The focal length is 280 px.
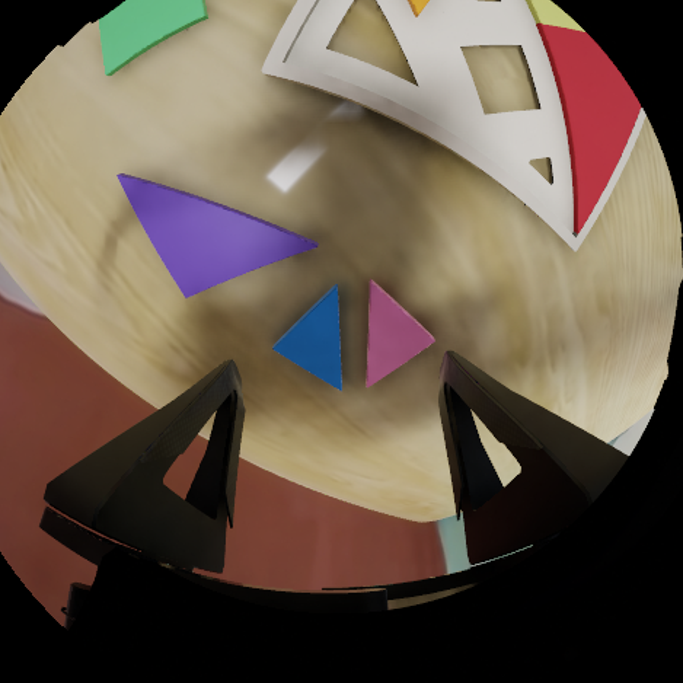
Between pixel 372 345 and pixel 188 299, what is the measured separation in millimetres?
79

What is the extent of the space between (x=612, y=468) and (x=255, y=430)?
6.81 inches

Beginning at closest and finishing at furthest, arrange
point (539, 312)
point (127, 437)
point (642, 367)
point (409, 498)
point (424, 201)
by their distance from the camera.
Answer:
point (127, 437), point (424, 201), point (539, 312), point (642, 367), point (409, 498)

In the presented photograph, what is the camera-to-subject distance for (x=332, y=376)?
4.92 inches

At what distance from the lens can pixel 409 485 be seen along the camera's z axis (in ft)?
0.763

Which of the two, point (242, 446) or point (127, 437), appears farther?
point (242, 446)

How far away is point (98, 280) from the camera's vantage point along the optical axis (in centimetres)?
9.2

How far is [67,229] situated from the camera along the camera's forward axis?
0.073 metres

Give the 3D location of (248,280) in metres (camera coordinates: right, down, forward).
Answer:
(-0.034, -0.023, 0.097)

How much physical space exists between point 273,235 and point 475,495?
111 mm

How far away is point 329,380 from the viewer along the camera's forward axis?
0.416 feet

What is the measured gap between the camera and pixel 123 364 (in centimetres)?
12.7

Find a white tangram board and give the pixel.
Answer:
[500,155]

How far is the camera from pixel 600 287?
96mm

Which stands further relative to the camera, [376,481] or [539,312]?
[376,481]

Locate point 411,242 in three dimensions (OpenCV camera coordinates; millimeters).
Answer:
(24, -34, 88)

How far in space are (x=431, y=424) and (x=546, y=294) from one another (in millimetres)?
101

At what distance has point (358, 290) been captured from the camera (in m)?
0.101
